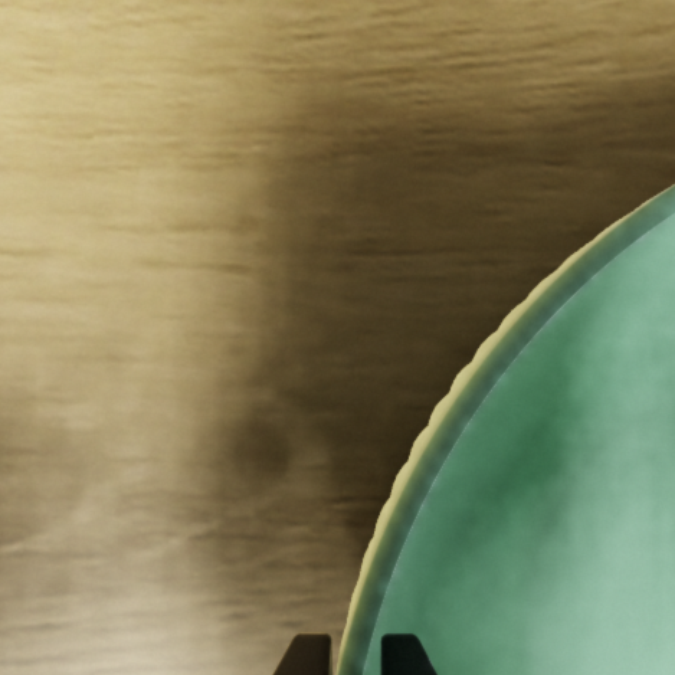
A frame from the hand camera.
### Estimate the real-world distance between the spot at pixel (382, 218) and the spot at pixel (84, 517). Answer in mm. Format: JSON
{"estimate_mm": 70}

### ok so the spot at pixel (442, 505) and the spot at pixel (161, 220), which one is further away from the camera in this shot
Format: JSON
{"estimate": "spot at pixel (161, 220)"}

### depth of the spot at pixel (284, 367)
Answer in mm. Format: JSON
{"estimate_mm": 160}

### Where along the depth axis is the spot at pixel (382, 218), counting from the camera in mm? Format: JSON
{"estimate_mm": 161}

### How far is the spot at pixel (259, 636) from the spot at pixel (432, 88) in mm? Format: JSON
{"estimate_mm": 97}

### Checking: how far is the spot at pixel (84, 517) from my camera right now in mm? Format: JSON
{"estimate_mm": 156}

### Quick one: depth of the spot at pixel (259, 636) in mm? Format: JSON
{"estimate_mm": 159}

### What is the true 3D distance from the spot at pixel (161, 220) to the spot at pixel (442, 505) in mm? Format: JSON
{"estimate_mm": 66}

